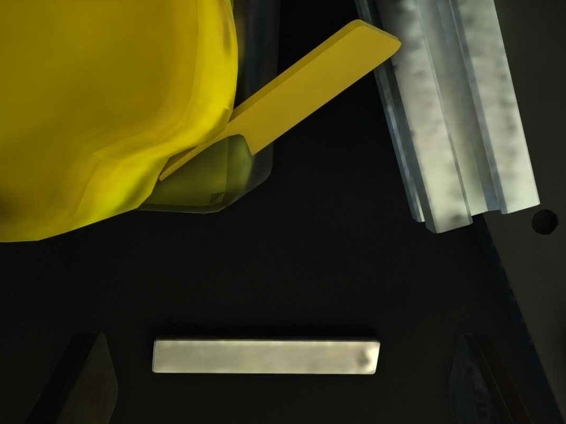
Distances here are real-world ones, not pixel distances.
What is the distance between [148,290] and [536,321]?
9.7 centimetres

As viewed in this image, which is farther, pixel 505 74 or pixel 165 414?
pixel 165 414

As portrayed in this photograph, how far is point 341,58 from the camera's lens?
6.7 cm

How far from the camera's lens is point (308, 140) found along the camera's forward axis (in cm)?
12.5

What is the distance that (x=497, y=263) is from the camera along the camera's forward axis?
12.1 centimetres

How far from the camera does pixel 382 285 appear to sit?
13.0 cm

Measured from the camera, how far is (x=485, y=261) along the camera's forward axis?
0.128 metres

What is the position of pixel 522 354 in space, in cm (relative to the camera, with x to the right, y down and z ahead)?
(6.4, 3.8, 13.1)

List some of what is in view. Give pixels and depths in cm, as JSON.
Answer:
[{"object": "metal strip", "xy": [241, 353], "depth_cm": 13.0}]

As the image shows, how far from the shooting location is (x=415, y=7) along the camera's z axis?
0.293 feet

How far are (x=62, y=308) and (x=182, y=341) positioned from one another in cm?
3.3

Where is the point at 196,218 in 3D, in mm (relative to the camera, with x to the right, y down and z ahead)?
(-22, 2, 129)

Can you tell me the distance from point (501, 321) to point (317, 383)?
5.1 cm

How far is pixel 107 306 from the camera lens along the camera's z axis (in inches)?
5.24

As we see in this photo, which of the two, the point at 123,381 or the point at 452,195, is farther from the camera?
the point at 123,381

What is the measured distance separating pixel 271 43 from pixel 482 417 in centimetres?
8.5

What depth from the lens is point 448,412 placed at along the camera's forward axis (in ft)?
0.440

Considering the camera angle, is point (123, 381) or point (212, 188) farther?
point (123, 381)
